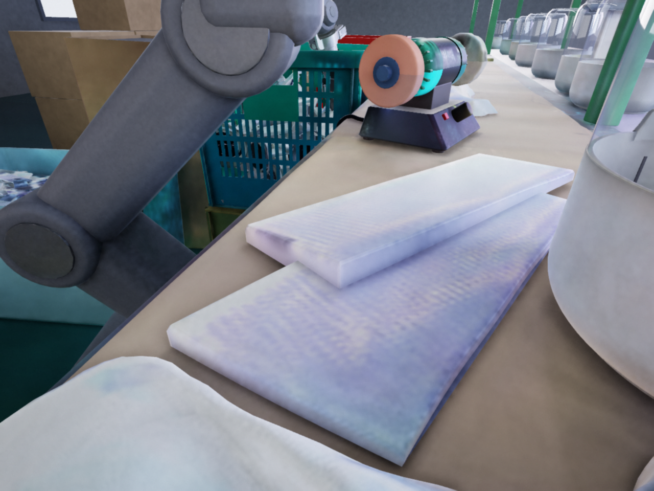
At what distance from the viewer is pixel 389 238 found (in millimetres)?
221

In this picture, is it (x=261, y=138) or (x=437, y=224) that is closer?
(x=437, y=224)

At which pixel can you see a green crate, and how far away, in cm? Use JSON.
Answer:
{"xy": [348, 56], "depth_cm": 80.4}

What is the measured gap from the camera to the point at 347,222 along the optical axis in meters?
0.250

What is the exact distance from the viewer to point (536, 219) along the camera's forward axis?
11.16 inches

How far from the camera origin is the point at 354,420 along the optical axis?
0.137 metres

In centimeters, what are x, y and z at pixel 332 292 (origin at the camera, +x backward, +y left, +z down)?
(-19.8, -0.3, 2.5)

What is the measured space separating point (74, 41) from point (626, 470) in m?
1.689

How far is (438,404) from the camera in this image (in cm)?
15.3

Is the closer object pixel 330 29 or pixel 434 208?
pixel 434 208

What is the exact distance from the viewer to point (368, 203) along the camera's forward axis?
0.284 meters

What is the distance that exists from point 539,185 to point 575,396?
0.215 m

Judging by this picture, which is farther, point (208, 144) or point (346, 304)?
point (208, 144)

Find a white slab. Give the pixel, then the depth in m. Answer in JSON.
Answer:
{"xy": [339, 229], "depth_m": 0.237}

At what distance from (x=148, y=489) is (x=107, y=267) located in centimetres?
60.7

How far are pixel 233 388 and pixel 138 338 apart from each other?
61 mm

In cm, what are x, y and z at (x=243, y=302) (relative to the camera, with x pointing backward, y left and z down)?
(-18.8, 4.2, 2.9)

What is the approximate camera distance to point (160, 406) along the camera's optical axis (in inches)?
4.76

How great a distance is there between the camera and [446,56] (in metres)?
0.460
